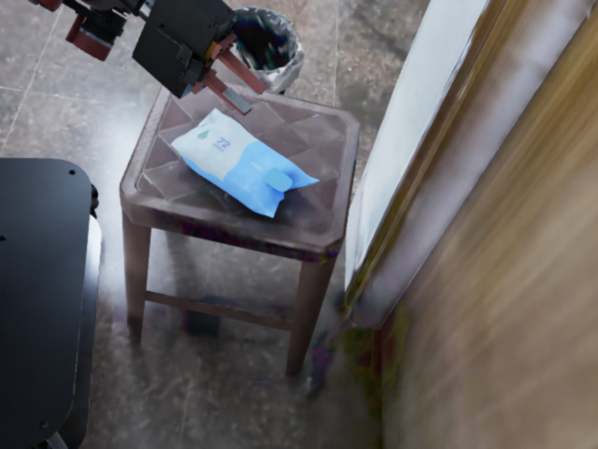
Is the spot at column 74, row 403 less than 2 m out from the lens? Answer yes or no.
Yes.
Please tell me the depth of the spot at column 590, row 363 as seen from the camera.
The spot at column 590, row 363 has a depth from the camera of 0.621 m.
How far away from the viewer does the spot at column 509, row 262 sit?
The image puts the spot at column 509, row 262 at a depth of 0.837 m.
Which is closer to the camera if you compare the spot at column 535, row 315 and the spot at column 130, row 253?
Looking at the spot at column 535, row 315 and the spot at column 130, row 253, the camera sits closer to the spot at column 535, row 315.
